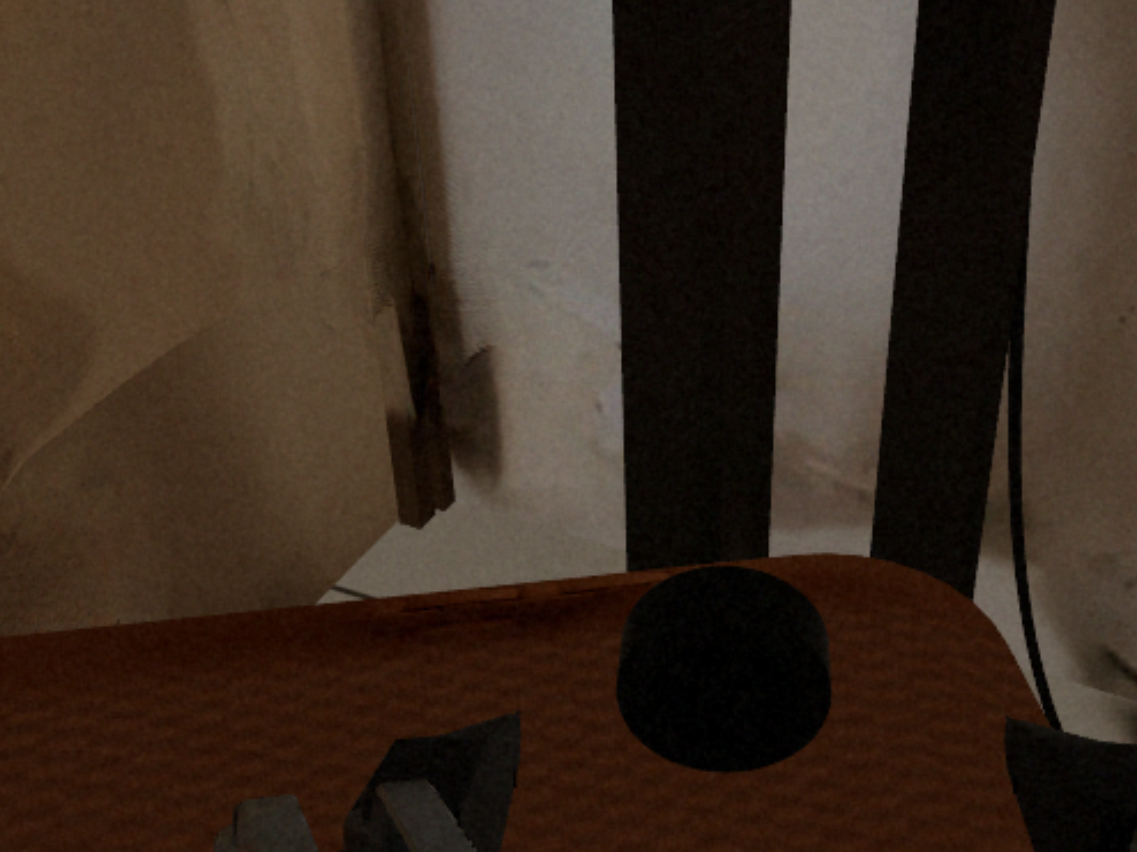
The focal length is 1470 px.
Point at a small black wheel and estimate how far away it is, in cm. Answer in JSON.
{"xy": [742, 680], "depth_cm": 27.8}
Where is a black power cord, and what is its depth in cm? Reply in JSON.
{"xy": [1029, 629], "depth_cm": 81.5}
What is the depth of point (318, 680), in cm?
31.3
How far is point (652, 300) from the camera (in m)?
0.512
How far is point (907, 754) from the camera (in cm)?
29.6
